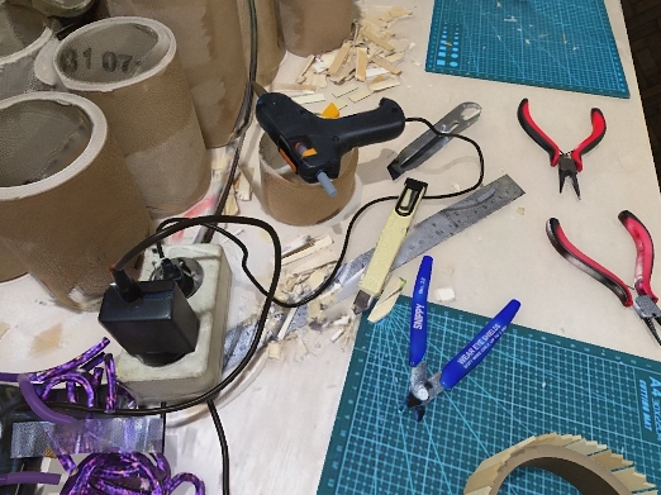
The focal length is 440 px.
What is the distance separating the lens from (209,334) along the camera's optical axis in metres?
0.286

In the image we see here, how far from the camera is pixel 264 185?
37.2 cm

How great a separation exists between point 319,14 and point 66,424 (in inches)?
18.11

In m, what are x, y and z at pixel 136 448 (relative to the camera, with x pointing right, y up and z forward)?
(-0.112, -0.116, 0.251)

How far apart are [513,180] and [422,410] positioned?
9.48 inches

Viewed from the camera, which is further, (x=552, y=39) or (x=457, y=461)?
(x=552, y=39)

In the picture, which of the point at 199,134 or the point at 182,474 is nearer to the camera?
the point at 182,474

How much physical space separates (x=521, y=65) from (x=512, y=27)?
0.270 ft

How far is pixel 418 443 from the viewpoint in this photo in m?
0.292

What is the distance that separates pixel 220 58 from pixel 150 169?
114mm

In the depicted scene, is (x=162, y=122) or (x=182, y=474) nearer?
(x=182, y=474)

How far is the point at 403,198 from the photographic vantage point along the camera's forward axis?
392 millimetres

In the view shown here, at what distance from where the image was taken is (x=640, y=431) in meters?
0.303

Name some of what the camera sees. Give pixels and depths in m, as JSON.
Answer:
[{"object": "purple cord", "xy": [108, 471], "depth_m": 0.239}, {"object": "steel ruler", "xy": [421, 238], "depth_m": 0.384}, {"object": "blue flush cutters", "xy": [470, 361], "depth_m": 0.317}, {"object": "tall cardboard tube", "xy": [17, 148], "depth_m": 0.284}]

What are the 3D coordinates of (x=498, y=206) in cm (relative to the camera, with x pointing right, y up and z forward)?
(15.1, 3.7, 40.7)

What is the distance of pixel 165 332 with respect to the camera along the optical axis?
252 mm

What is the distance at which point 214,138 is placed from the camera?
1.419 ft

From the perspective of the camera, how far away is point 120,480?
0.835ft
